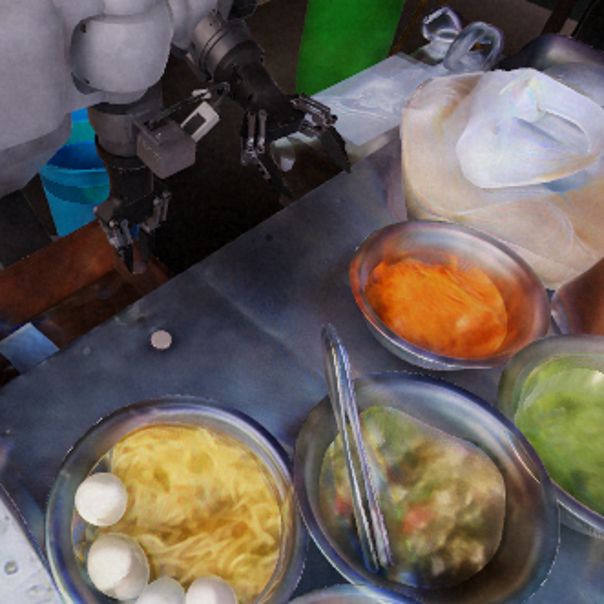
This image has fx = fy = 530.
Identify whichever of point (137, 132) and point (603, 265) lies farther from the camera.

point (603, 265)

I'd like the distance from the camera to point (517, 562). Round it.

approximately 19 inches

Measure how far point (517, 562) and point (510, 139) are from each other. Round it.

approximately 20 inches

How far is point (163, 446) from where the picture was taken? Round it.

approximately 19 inches

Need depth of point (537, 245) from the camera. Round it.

approximately 29 inches

